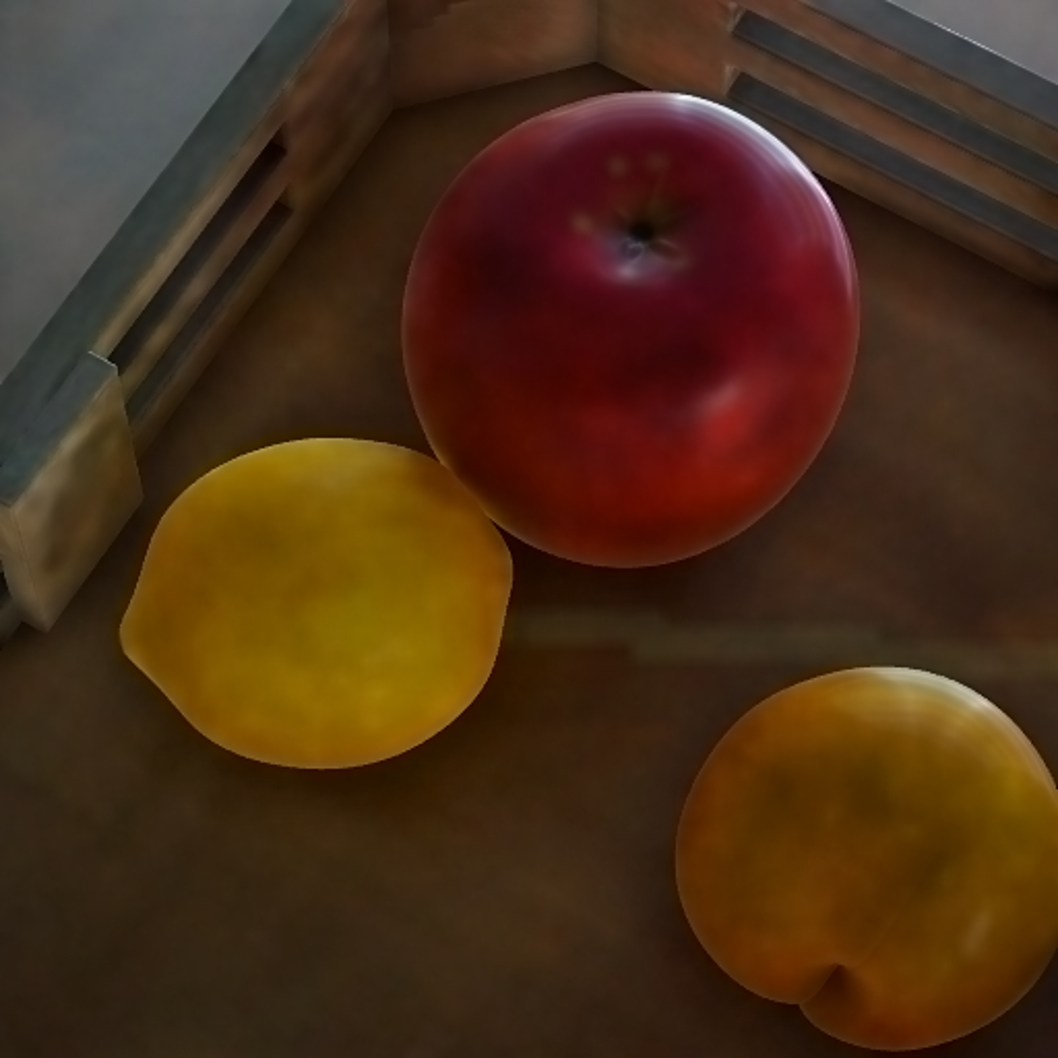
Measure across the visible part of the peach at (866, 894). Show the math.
Real size ≈ 6.0 cm
Edges: (866, 667), (866, 1047)
Size in pixels = 1047 − 667 = 380 px
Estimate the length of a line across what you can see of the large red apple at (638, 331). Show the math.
Real size ≈ 7.5 cm
Edges: (481, 151), (782, 495)
Size in pixels = √((782 − 481)² + (495 − 151)²) = 457 px
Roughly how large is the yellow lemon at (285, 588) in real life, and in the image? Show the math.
Real size ≈ 5.9 cm
Edges: (149, 543), (495, 659)
Size in pixels = √((495 − 149)² + (659 − 543)²) = 365 px
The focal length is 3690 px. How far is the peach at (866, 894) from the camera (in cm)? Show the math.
Distance from the camera = focal length × real size ÷ size in pixels = 3690 × 6.0 ÷ 380 = 58.3 cm
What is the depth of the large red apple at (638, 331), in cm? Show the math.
Distance from the camera = focal length × real size ÷ size in pixels = 3690 × 7.5 ÷ 457 = 60.6 cm
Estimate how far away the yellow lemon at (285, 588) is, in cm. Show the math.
Distance from the camera = focal length × real size ÷ size in pixels = 3690 × 5.9 ÷ 365 = 59.6 cm
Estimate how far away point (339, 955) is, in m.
0.61
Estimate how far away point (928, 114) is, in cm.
64.6
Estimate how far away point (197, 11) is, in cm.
69.8
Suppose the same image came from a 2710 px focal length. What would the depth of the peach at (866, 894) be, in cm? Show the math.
Distance from the camera = focal length × real size ÷ size in pixels = 2710 × 6.0 ÷ 380 = 42.8 cm
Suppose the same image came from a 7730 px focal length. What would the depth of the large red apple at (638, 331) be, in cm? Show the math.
Distance from the camera = focal length × real size ÷ size in pixels = 7730 × 7.5 ÷ 457 = 126.9 cm
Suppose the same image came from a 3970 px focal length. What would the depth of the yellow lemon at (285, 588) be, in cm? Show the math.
Distance from the camera = focal length × real size ÷ size in pixels = 3970 × 5.9 ÷ 365 = 64.2 cm
